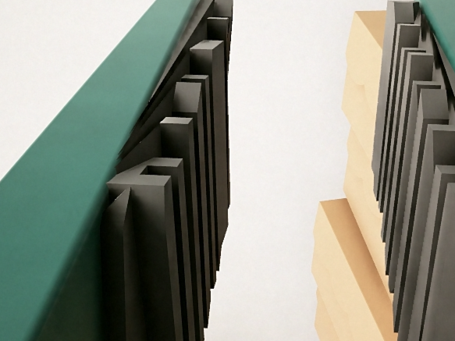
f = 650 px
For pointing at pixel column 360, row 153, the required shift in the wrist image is down.
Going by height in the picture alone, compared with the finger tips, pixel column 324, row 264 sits lower.
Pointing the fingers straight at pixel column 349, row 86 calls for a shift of 3.3 centimetres right and 14.8 centimetres down.
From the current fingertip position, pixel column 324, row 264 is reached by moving 2.1 centimetres right, 28.1 centimetres down and 29.7 centimetres forward.
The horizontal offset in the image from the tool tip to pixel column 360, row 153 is 4.2 centimetres right.
